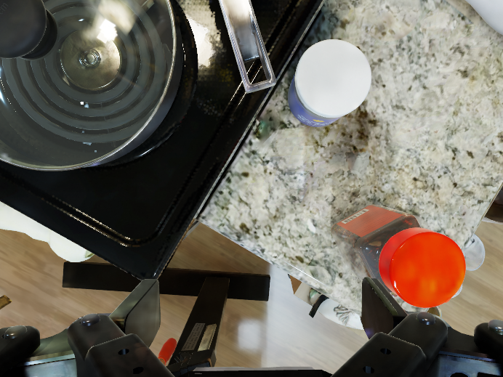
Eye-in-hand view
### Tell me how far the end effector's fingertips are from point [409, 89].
That's about 31.9cm.

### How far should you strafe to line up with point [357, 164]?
For point [357, 164]: 10.1cm right.

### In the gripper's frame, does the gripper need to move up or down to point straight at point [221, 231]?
The gripper should go down.

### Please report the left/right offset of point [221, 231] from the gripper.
5.1cm left, approximately.

